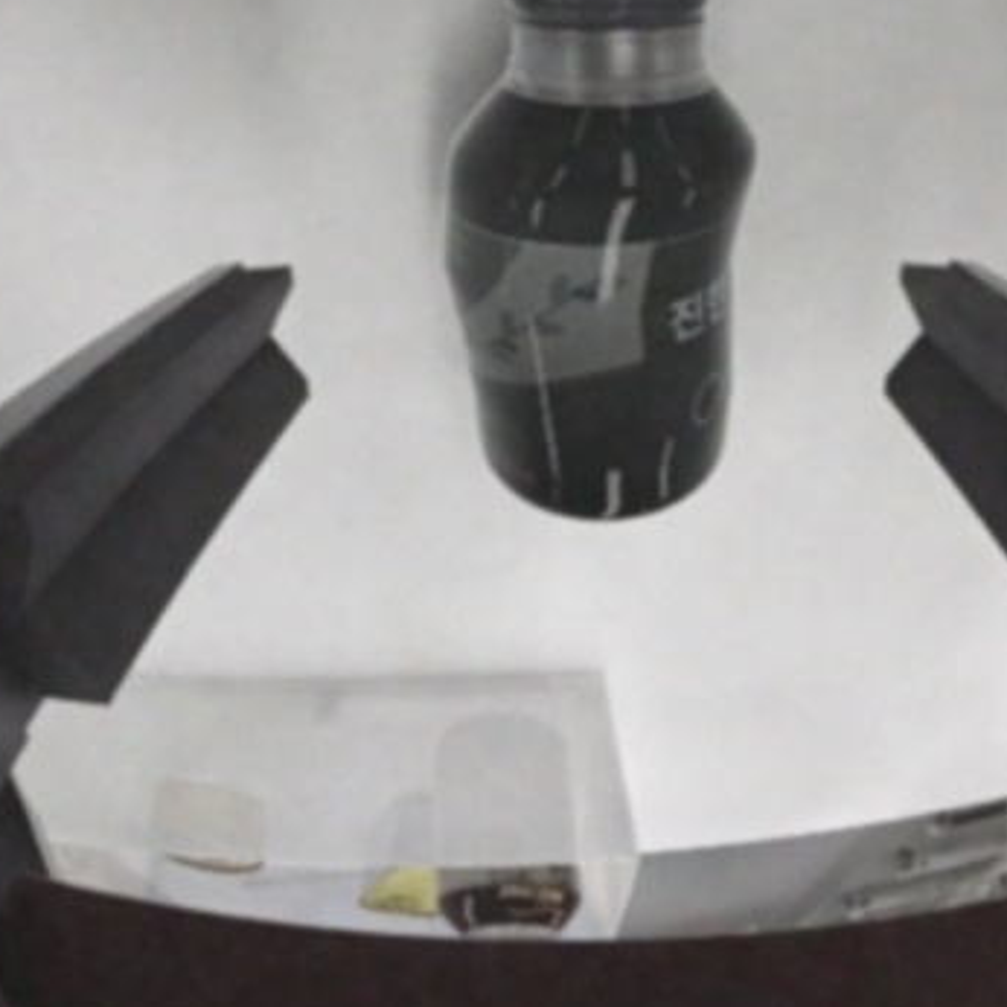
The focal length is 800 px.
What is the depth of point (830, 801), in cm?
51.4
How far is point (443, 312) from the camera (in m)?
0.220
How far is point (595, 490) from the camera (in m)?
0.182
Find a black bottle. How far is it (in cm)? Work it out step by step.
Pixel: (641, 321)
Opposite edges: (443, 266), (733, 266)
Size in the image = 733 - 443 = 290 px
Physical size ≈ 6.0 cm
Distance from the camera = focal length * physical size / size in the image = 800 * 6.0 / 290 = 16.6 cm
